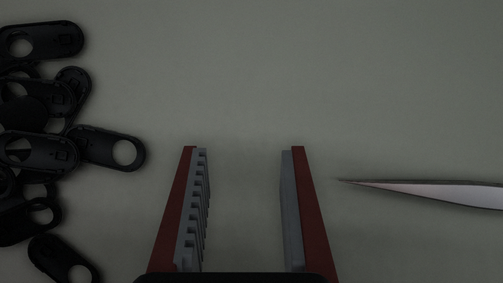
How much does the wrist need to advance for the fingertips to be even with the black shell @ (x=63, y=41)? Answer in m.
Looks like 0.050 m.
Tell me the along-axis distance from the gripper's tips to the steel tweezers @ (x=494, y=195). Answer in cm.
1.0 cm.
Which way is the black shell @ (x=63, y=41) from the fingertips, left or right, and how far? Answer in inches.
Probably 2.7 in to the left.
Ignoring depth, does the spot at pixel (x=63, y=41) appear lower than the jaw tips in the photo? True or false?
False.
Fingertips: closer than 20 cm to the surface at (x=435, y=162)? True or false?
True.
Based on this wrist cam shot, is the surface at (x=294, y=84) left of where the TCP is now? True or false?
False.
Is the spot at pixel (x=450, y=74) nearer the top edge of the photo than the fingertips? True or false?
True.
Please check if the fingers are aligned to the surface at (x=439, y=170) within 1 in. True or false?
False.
